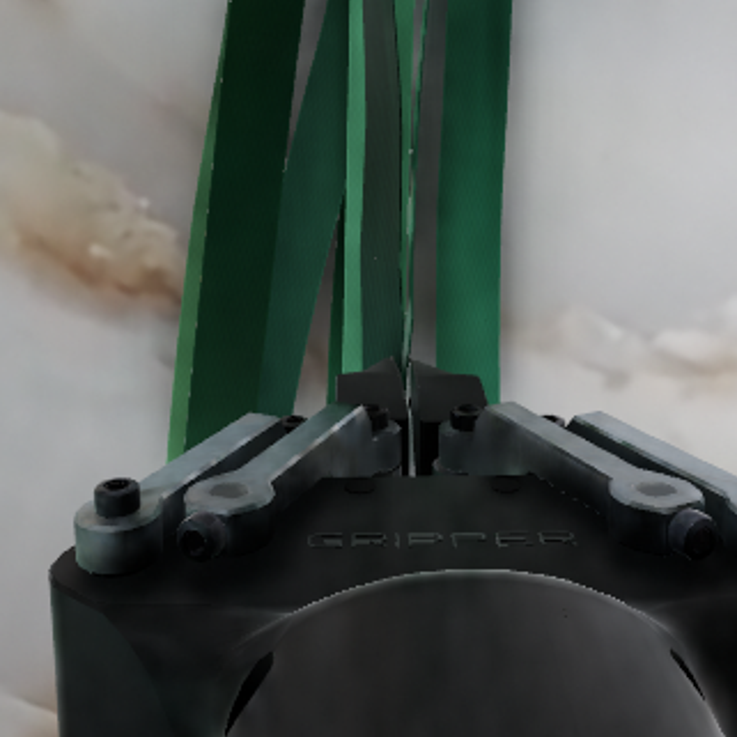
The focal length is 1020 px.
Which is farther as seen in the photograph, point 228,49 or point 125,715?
point 228,49

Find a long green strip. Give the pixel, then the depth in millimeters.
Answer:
[469, 157], 251 millimeters

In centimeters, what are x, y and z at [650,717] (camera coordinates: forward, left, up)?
(8.1, -2.1, -2.6)

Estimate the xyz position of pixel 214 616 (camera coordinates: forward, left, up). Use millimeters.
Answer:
(113, 17, -26)

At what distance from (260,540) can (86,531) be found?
20 mm

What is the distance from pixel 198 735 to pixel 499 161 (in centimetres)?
17.5

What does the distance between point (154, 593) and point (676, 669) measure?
0.183 ft

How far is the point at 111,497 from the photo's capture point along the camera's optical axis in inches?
4.70

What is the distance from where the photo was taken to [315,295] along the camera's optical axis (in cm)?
26.1

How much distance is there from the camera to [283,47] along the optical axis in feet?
0.717

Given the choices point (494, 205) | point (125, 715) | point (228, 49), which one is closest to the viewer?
point (125, 715)

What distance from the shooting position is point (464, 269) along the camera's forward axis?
256 mm

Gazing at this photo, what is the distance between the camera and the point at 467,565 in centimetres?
12.3

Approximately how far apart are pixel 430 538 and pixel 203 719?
0.036 metres

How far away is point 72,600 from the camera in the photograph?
0.117 meters

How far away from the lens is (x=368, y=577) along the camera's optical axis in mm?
121

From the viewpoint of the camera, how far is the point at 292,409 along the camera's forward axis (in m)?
0.265

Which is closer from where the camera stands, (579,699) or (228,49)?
(579,699)
